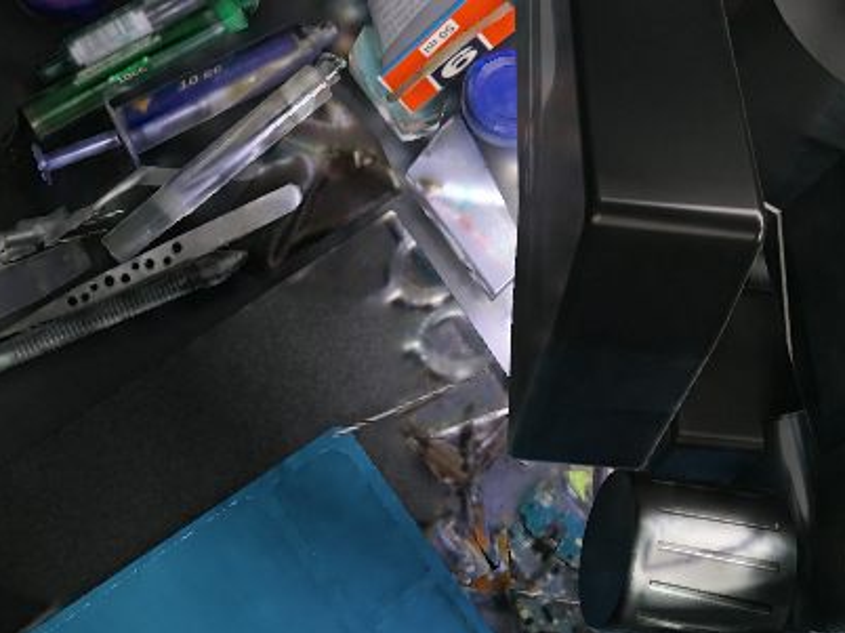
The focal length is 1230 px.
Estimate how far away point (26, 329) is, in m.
0.482
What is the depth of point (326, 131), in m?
0.495
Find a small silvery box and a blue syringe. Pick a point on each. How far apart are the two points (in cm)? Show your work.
Small silvery box: at (452, 169), depth ≈ 48.5 cm
Blue syringe: at (181, 93), depth ≈ 48.2 cm
Difference across the image ≈ 11.1 cm
Depth difference = 48.5 − 48.2 = 0.3 cm
Distance = √(difference across the image² + depth difference²) = √(11.1² + 0.3²) = 11.1 cm
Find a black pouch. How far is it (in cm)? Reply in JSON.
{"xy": [352, 162], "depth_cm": 49.6}
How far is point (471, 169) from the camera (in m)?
0.485
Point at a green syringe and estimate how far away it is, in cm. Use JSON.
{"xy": [89, 41], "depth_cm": 49.0}
